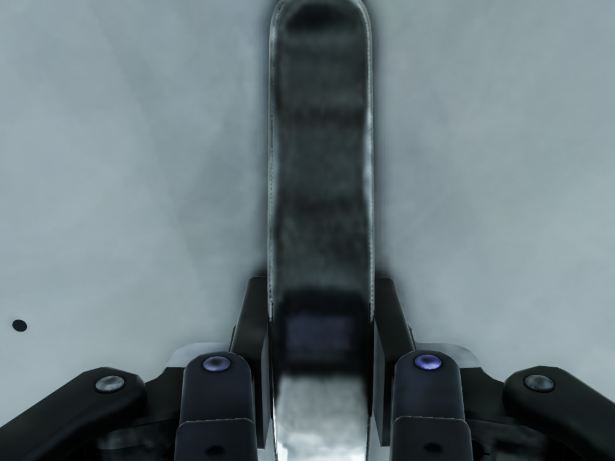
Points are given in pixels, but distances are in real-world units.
(1) Now find how far pixel (145, 9) is from pixel (487, 391). A rough figure will do. Say it as you would aloud.
Solution: four inches
(2) How far from pixel (459, 221) is pixel (205, 0)? A rough figure will do. Say it as you would aloud.
Solution: three inches
(3) How far into the scene is pixel (205, 0), counting from the camera? A rough figure will do. Say it as you would aloud.
Solution: six inches
(4) Distance of pixel (459, 221) from the lens? A rough figure will do. Say it as you would aloud.
Solution: seven inches
(5) Say the depth of pixel (279, 344). A rough figure will do. Say it as you would aloud.
Solution: six inches
(6) At what distance from the camera does pixel (45, 33) appear? A rough figure will do. Say it as you would aloud.
Solution: six inches
(7) Estimate the distance between the camera and pixel (487, 391). A rough figure will do. Say it as you would aloud.
Solution: six inches
